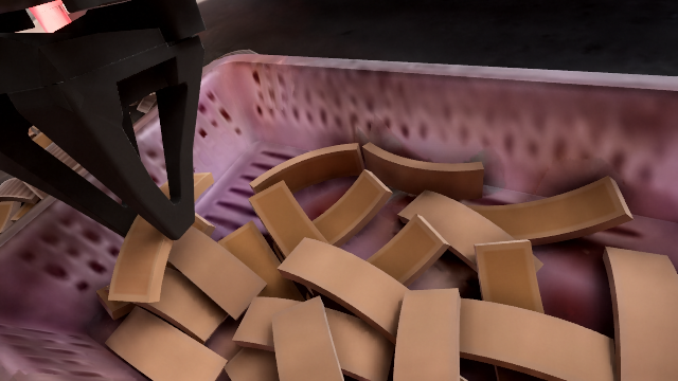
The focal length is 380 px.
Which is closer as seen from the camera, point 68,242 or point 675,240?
point 675,240

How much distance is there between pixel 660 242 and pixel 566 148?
0.178 feet

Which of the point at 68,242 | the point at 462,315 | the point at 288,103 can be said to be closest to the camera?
the point at 462,315

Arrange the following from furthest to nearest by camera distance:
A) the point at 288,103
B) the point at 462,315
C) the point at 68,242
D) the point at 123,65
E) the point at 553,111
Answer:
the point at 288,103
the point at 68,242
the point at 553,111
the point at 462,315
the point at 123,65

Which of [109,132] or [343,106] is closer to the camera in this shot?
[109,132]

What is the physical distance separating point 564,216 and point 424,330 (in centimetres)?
8.5

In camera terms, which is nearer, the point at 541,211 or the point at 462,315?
the point at 462,315

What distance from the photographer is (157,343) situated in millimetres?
171

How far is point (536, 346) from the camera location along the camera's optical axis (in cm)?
13.1

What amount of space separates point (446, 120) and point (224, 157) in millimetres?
149

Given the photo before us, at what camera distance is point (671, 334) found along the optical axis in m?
0.127

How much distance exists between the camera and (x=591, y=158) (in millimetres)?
168

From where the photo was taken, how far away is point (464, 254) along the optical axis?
6.53 inches

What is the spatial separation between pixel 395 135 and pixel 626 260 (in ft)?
0.391

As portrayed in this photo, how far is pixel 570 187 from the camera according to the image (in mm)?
179

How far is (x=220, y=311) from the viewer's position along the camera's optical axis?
0.181 meters

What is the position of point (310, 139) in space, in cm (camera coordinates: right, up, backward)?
(-1.8, 3.4, -25.0)

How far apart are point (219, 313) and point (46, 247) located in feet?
0.304

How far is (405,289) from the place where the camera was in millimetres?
162

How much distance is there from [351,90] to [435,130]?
0.173 feet

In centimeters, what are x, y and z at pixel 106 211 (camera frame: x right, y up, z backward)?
(-9.5, -0.8, -15.7)

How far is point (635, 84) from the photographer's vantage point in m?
0.150

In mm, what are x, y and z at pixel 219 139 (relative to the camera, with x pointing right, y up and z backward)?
(-80, 35, -258)
